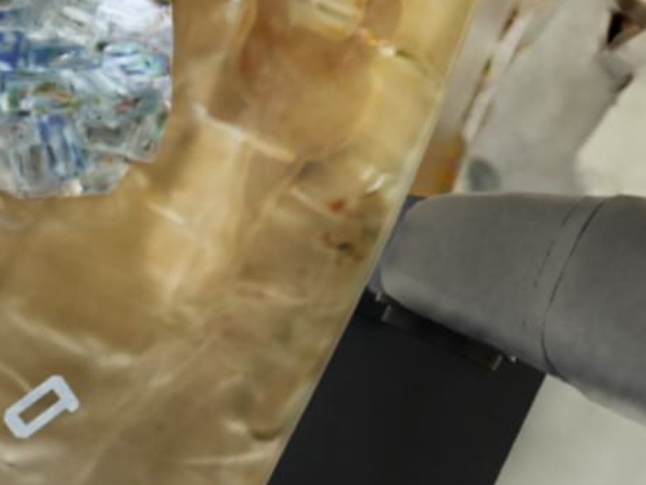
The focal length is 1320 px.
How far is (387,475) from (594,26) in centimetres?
45.4

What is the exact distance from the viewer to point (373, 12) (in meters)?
0.252

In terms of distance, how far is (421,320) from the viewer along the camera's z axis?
74.1 cm

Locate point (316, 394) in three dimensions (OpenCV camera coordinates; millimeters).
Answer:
(-4, 124, 1095)

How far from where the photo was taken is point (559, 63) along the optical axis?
3.936ft

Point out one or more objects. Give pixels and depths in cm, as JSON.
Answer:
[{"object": "loose wafer", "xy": [14, 427], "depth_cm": 23.2}]

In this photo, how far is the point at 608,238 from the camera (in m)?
0.544

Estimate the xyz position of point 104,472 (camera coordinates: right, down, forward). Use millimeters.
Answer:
(-37, 40, 236)

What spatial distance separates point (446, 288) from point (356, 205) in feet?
1.276

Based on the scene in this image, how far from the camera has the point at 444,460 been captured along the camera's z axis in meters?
1.110

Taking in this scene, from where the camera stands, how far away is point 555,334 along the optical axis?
0.548 metres

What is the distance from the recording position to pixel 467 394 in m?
1.118

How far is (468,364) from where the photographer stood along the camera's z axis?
1120mm
